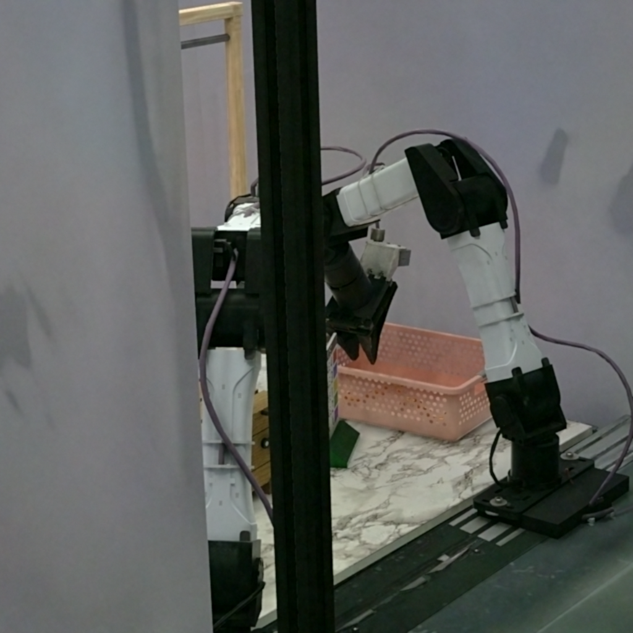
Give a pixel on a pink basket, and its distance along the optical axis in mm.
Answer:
[424, 386], 2393 mm

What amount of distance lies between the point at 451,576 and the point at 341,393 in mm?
517

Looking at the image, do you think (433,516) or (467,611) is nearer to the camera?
(467,611)

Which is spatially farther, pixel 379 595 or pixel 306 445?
pixel 379 595

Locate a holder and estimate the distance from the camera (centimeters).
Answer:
(344, 455), 234.4 centimeters

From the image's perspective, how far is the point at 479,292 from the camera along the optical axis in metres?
2.200

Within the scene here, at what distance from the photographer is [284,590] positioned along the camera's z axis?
46.88 inches

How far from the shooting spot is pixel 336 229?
7.802 ft

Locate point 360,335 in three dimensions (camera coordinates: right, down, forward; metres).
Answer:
(0.063, 0.028, 2.487)

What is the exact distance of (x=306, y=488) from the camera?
1153mm

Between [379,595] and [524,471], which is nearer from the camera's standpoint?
[379,595]

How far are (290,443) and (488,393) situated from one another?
1084 millimetres

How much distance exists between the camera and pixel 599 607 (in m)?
1.950

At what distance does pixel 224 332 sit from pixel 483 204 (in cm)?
54.9

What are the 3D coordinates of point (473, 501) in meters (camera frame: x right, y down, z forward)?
(0.199, 0.233, 2.175)

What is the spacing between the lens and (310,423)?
3.749 feet

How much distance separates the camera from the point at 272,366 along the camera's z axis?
3.733ft

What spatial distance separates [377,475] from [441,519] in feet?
0.488

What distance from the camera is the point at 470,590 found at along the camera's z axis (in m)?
1.995

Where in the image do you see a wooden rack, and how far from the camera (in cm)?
(232, 54), 237.5 cm
